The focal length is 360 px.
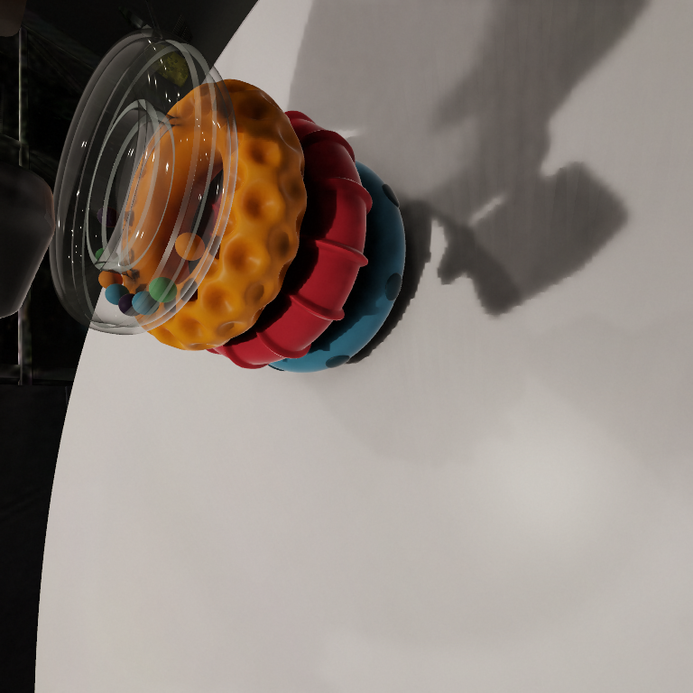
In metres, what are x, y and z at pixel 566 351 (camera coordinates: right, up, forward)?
(0.068, -0.002, 0.112)

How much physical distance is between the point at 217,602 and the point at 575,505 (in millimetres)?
194

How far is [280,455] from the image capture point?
184mm

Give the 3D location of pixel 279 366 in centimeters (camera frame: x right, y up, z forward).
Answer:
(-2.9, -0.9, 15.9)

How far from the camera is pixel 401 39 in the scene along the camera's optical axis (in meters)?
0.16

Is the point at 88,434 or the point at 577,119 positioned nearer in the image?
the point at 577,119

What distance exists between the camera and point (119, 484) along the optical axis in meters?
0.29

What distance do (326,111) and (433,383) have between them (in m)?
0.15

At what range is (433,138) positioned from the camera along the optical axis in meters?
0.15

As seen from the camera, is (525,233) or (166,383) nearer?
(525,233)

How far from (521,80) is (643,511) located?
143 millimetres

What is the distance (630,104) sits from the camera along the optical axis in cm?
10.9

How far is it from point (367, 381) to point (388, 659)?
4.15 inches

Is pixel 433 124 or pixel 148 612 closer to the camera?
pixel 433 124

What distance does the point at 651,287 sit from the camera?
0.333 ft

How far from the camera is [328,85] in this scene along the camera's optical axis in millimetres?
189

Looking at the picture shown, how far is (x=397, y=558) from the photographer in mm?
140
